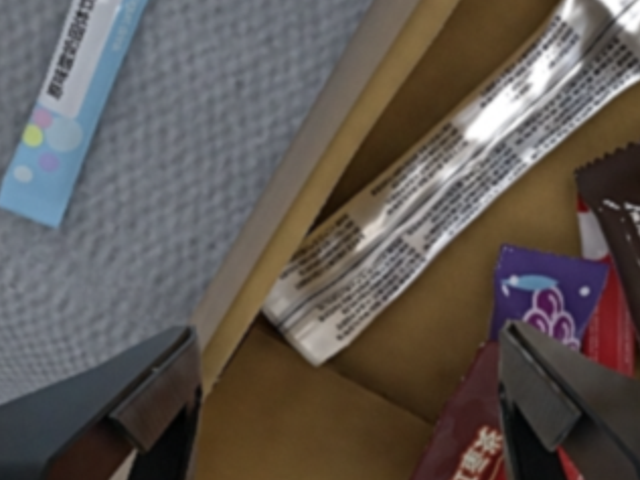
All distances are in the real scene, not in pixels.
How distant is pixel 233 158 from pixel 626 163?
0.129m

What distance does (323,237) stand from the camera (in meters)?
0.318

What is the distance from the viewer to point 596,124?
311 millimetres

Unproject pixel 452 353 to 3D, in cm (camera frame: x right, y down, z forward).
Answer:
(4.4, 3.7, 34.2)

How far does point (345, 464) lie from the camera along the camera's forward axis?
0.355m

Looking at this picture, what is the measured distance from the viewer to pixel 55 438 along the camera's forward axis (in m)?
0.120

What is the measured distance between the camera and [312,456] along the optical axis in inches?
13.92

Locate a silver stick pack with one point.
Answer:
(420, 203)

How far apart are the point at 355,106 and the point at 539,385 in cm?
8.6

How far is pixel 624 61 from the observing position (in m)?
0.290

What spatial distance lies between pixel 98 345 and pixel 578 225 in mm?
177

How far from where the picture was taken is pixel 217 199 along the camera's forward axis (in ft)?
1.160

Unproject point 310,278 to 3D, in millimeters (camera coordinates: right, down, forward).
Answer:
(-3, 12, 323)

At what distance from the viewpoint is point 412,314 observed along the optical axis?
0.338 metres

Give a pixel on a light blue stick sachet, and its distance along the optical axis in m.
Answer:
[88,25], 0.325 m
